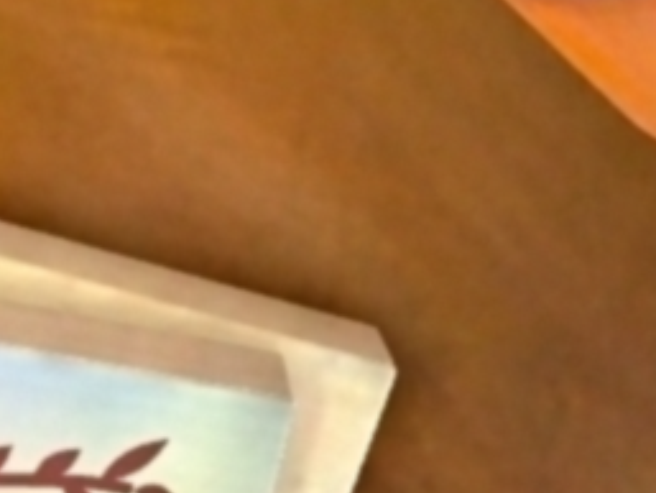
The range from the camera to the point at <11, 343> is 5.4 inches.
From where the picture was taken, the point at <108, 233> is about 6.4 inches away.
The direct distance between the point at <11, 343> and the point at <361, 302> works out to 2.0 inches.
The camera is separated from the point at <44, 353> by 5.4 inches.
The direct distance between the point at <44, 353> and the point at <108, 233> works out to 1.2 inches.
